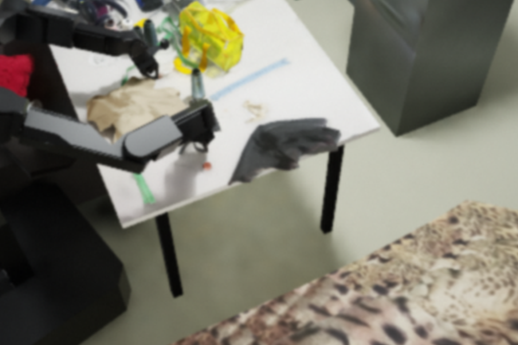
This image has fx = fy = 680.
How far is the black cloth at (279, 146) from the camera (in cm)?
230.5
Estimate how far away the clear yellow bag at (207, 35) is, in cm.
246.8
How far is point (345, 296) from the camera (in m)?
2.392
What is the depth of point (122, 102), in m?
2.288
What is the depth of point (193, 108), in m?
2.002
